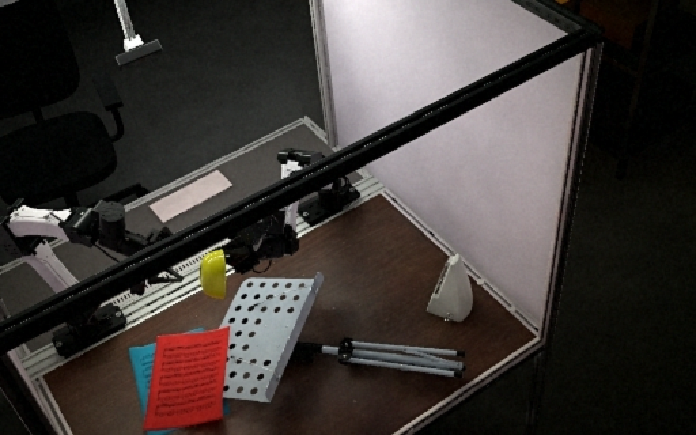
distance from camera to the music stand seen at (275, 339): 7.1 feet.
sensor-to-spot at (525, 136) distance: 6.1 feet.
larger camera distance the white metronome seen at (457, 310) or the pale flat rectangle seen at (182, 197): The pale flat rectangle.
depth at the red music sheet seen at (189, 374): 7.1 feet.
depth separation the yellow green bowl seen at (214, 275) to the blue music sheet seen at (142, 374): 1.1 feet.
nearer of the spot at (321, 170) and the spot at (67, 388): The spot at (321, 170).
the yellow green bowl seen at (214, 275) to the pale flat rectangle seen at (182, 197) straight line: 2.8 feet.
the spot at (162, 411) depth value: 6.9 feet.
